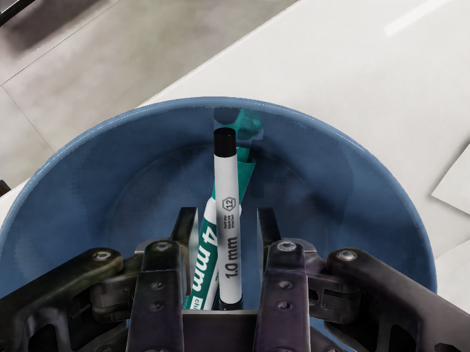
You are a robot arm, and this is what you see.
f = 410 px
vertical gripper-frame offset to pixel column 290, row 157 (cm)? A rough figure will do. Format: JSON Count up as positive.

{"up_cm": 3}

vertical gripper-frame offset to pixel column 390, row 25 (cm)? A rough figure will do. Format: JSON Use signs: + is up.

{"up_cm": 9}

vertical gripper-frame offset to pixel column 447, row 30 (cm)? A rough figure will do. Format: JSON Positive means up.

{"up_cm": 8}

Is pixel column 390, row 25 to the gripper's left or to its right? Format: JSON

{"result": "right"}

Depth reading at pixel column 390, row 25 (cm)? A rough figure will do. Format: JSON

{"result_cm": 19}

If I'm looking through this camera, how far away is pixel column 447, row 30 (cm)? A rough figure will do. Format: JSON

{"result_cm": 19}

Right or left: which way to slide the gripper toward pixel column 290, row 157? Format: JSON

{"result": "right"}

